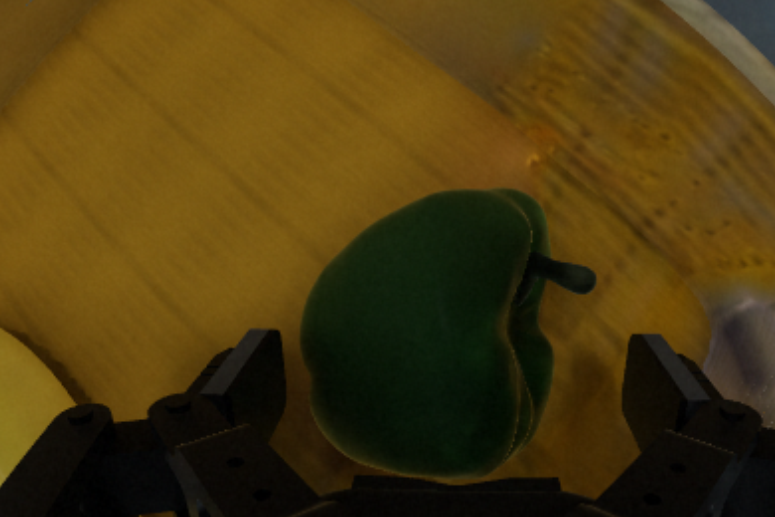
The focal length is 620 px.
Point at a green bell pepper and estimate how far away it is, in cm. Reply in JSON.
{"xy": [424, 321], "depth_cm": 12.2}
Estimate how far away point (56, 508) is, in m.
0.077
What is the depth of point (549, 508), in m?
0.082
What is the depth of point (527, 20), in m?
0.170
